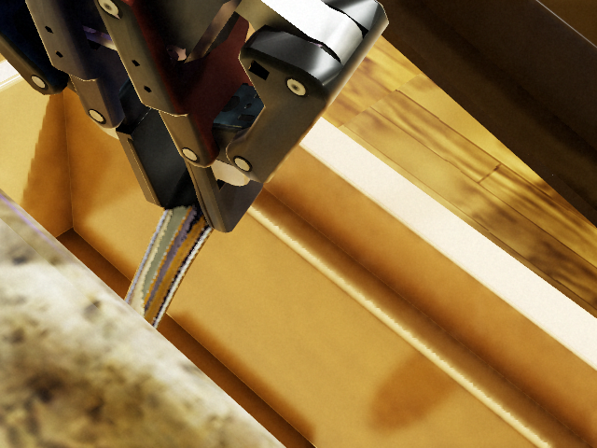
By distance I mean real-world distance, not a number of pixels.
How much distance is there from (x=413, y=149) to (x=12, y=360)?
1.401m

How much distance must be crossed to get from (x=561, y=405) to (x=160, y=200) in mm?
136

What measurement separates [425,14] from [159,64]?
87.0 cm

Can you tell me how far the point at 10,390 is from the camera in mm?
269

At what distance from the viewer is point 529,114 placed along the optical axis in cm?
103.5

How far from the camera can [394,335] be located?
0.377 meters

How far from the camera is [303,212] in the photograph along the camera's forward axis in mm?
403

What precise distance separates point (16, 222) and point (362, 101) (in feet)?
4.675

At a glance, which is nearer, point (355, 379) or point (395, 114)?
point (355, 379)

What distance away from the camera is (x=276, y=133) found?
0.899ft

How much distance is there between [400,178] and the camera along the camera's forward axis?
1.240 feet

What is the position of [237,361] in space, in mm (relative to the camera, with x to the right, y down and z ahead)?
(-24, 55, 469)

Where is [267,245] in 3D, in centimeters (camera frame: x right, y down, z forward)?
(-1.1, 0.8, 40.6)

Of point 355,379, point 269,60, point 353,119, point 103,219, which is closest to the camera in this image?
point 269,60

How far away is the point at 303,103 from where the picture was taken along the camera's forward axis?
25.6 cm

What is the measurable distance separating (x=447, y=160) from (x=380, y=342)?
127.6 centimetres

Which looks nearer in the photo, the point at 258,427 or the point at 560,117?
the point at 258,427

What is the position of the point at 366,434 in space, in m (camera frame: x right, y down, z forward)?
(0.024, 0.076, 0.423)

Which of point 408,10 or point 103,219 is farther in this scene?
point 408,10

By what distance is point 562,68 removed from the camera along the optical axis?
100.1 centimetres

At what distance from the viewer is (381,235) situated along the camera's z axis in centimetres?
37.7

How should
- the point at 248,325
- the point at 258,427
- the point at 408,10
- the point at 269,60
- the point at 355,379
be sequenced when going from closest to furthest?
the point at 269,60 < the point at 258,427 < the point at 355,379 < the point at 248,325 < the point at 408,10

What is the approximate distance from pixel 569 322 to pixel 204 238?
0.362 ft
